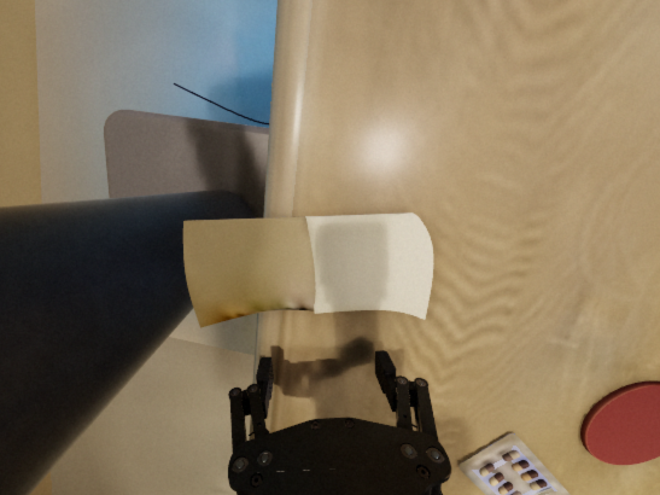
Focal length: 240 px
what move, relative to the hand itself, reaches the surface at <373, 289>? right: 35 mm, up: 50 mm, forward: 16 mm
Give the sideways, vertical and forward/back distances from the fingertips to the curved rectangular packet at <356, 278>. right: 23 mm, up: 58 mm, forward: 17 mm
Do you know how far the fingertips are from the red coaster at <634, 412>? 269 mm
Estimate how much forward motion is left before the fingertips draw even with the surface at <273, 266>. 20 mm
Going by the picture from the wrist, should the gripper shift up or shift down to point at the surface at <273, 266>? up
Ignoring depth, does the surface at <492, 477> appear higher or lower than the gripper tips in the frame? lower
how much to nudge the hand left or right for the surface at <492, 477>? right: 162 mm
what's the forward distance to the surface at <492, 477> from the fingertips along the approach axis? 21 mm
